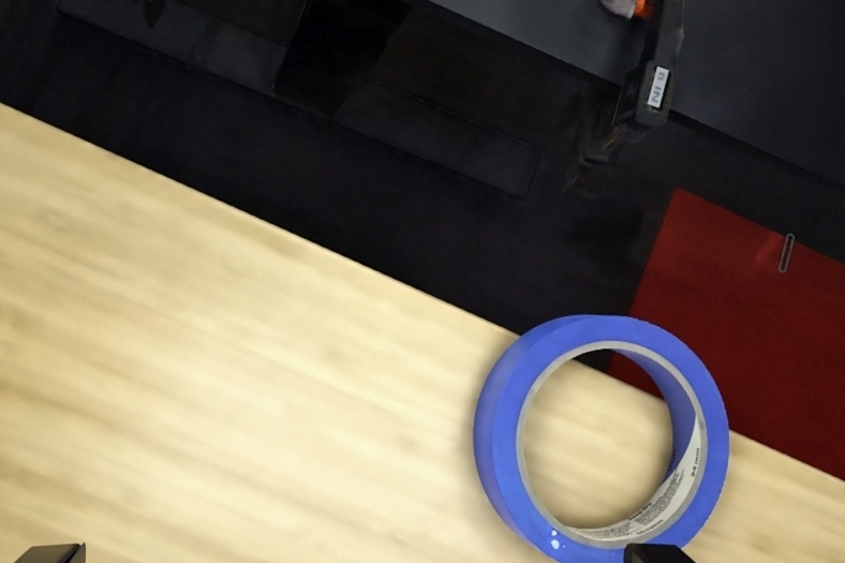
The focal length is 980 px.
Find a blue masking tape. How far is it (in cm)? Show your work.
Location: (703, 461)
Edge pixels: (472, 445), (729, 445)
Span in pixels = 729 - 472 = 257 px
Physical span ≈ 10.5 cm
Distance from the camera = focal length * physical span / span in pixels = 980 * 10.5 / 257 = 40.0 cm
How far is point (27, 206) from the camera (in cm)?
38.6
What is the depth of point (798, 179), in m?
1.355
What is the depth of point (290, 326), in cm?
40.0
